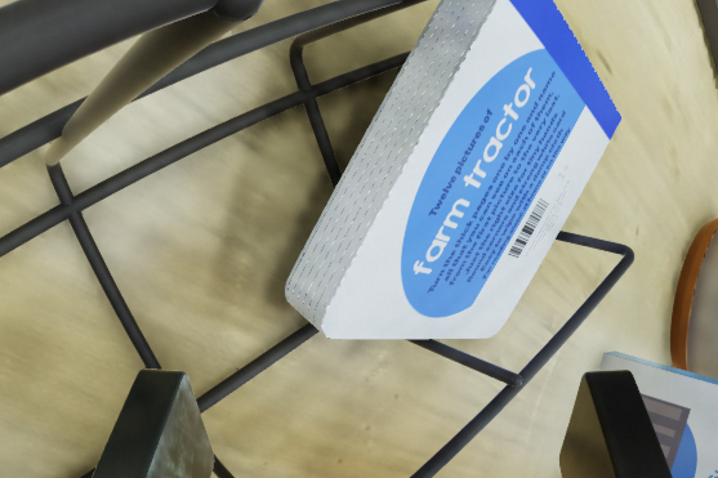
Q: How much left-right adjustment before the fingers are lined up with pixel (x=70, y=428)? Use m.
A: left 0.076 metres
Q: If the gripper moves 0.03 metres in the direction it points, is it still short of pixel (x=70, y=428), or not?
A: no
Q: in the cam frame, jaws up or down toward pixel (x=70, y=428)
A: down
